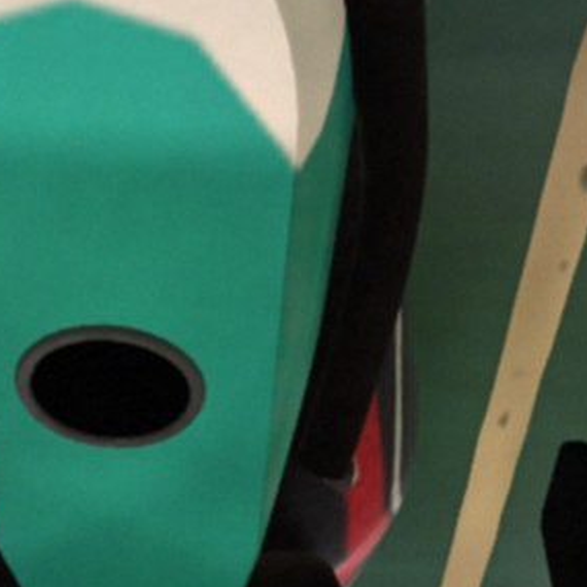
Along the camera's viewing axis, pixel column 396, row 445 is 14.9 cm out.
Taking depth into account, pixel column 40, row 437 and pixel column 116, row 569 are 2.1 cm apart.
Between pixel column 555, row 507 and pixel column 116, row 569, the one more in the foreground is pixel column 116, row 569.
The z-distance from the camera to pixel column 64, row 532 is 8.0 cm.
